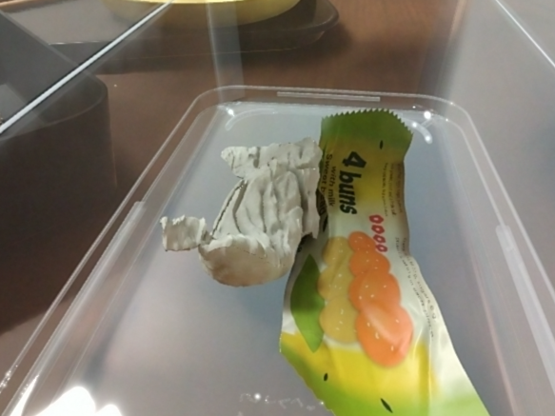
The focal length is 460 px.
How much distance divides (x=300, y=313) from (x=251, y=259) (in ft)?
0.071

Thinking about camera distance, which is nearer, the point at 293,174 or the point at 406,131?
the point at 293,174

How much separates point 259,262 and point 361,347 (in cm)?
3.5

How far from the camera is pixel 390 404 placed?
10.7 centimetres

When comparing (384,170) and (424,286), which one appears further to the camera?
(384,170)

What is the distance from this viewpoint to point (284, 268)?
13.3 cm

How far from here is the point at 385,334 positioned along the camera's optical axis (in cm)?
12.1

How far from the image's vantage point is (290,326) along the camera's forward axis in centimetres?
12.0

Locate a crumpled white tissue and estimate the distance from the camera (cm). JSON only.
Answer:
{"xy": [289, 184], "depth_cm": 15.4}

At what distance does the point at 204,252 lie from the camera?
125mm

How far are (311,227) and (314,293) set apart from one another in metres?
0.024

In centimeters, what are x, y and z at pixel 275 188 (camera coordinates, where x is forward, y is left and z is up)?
(15.1, 0.1, 0.6)

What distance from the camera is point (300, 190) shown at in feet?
0.520

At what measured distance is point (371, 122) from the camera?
0.195m

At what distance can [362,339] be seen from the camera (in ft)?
0.397

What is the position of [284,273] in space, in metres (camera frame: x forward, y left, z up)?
(0.136, -0.002, -0.019)

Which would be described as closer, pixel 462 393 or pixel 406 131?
pixel 462 393
